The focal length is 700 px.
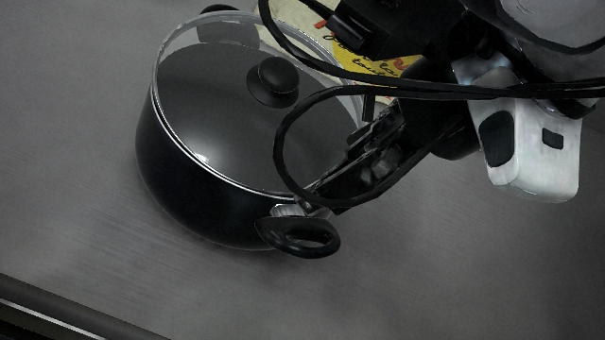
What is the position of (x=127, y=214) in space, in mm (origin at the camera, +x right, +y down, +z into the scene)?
(-180, 46, 723)

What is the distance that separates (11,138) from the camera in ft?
2.402

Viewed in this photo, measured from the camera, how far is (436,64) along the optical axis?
44.0 centimetres

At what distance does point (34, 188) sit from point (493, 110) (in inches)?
18.86

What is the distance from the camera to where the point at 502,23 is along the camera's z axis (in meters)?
0.336

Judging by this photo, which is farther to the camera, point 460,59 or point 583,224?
point 583,224

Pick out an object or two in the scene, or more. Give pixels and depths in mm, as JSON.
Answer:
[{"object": "black pot", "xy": [221, 212], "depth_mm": 688}]

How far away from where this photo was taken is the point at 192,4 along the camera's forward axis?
3.474 feet

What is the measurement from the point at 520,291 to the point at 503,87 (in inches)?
21.96

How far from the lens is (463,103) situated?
0.439 metres

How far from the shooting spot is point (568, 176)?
16.50 inches

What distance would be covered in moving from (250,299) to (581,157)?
76.2 centimetres

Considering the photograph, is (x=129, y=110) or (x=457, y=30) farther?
(x=129, y=110)

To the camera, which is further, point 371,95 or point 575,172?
point 575,172

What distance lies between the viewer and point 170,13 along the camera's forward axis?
101.7 centimetres

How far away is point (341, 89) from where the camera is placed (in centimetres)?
35.6

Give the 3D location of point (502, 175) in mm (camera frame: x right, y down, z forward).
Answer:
(113, 3, 398)
